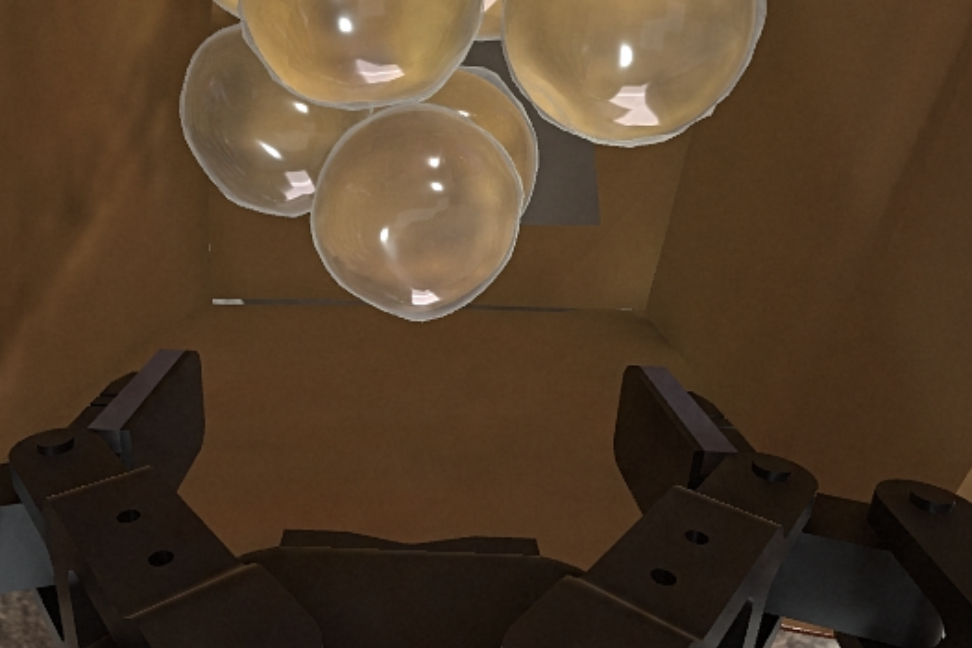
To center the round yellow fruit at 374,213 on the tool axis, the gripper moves 1.3 centimeters to the left and 2.0 centimeters up.
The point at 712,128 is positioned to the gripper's right.
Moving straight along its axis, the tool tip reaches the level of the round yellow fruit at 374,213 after 9.7 centimeters.
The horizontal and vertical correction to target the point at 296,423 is 4.4 centimeters to the left and 6.2 centimeters down.
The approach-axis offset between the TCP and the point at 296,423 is 10.4 centimeters.
